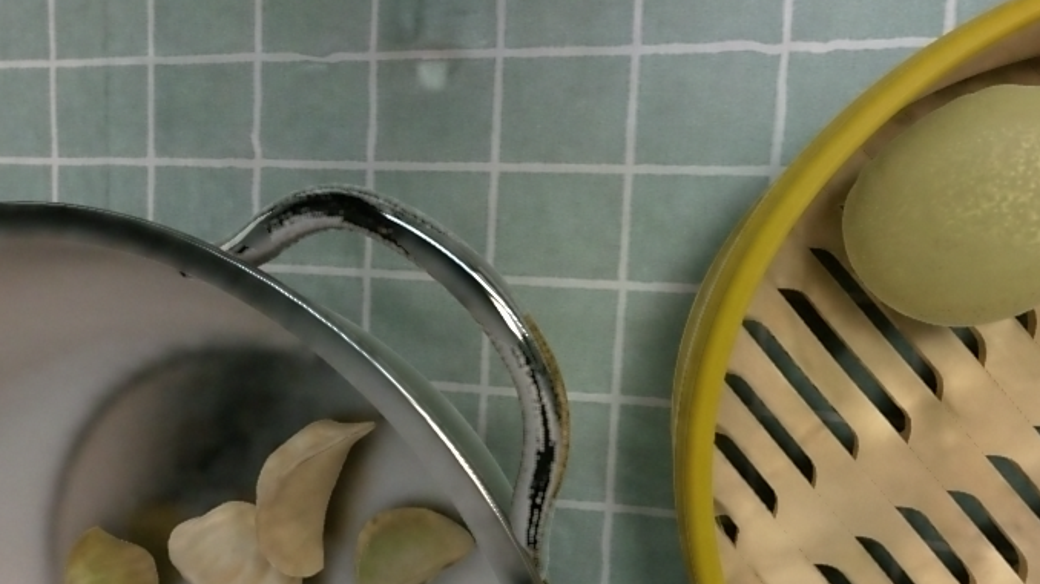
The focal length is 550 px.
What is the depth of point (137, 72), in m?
0.216
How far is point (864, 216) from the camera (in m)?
0.125
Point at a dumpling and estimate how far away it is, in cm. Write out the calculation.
Pixel: (299, 520)
Opposite edges: (274, 566), (328, 420)
Apparent size = √((328 - 274)² + (566 - 420)²) = 156 px
Actual size ≈ 4.9 cm
Depth = focal length × actual size / apparent size = 550 × 4.9 / 156 = 17.3 cm
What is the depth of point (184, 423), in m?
0.208
